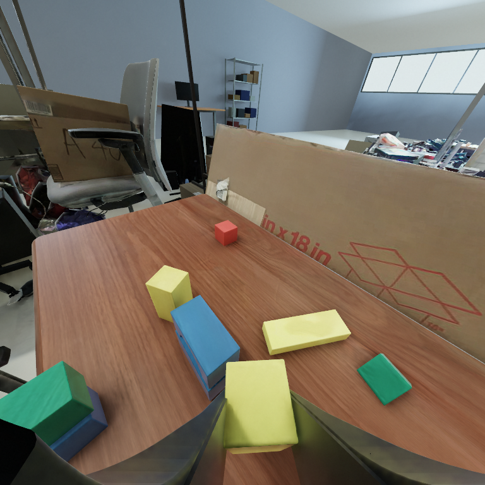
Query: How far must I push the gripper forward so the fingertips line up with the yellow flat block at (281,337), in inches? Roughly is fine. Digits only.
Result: 3
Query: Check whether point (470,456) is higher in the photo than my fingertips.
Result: no
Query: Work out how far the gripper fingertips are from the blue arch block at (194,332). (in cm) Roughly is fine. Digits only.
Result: 7
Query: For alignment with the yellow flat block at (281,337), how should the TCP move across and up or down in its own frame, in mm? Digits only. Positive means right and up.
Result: (33, -38)
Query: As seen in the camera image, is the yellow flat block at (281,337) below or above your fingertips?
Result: above
